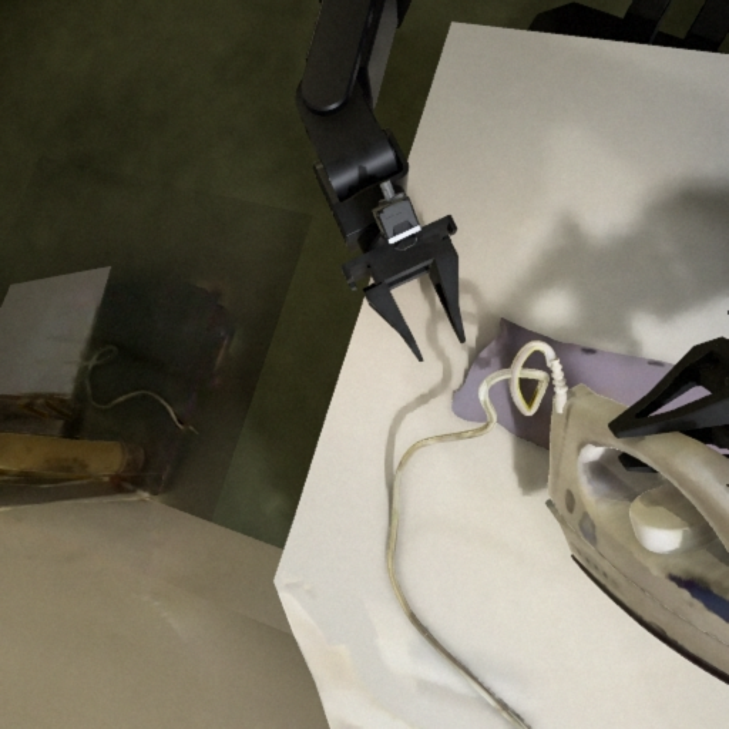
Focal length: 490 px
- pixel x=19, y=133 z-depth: 167.4 centimetres
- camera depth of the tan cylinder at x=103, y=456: 130.4 centimetres
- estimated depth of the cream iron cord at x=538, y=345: 35.4 centimetres
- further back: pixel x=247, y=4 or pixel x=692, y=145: Pixel x=247, y=4
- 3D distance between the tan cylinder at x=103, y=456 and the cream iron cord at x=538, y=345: 128.4 centimetres
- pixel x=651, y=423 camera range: 27.7 centimetres
